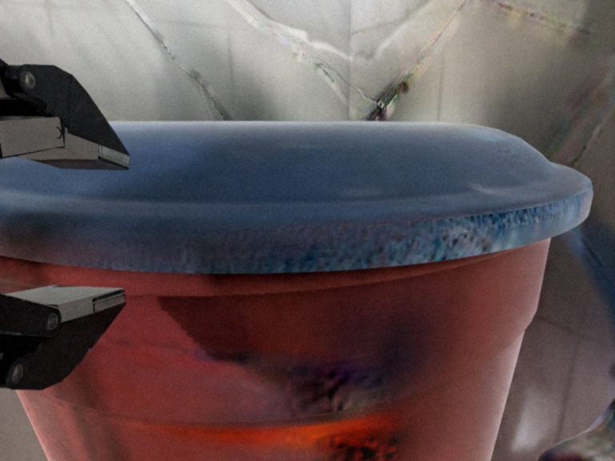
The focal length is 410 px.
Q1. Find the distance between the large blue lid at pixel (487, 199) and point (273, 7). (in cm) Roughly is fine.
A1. 63

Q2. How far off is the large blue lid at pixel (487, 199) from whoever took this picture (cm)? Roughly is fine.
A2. 21

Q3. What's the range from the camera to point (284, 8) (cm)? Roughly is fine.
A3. 71

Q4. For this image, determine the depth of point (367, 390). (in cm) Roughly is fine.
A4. 22

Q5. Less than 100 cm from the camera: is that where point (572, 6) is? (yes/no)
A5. Yes

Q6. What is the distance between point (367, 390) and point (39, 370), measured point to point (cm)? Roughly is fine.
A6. 16

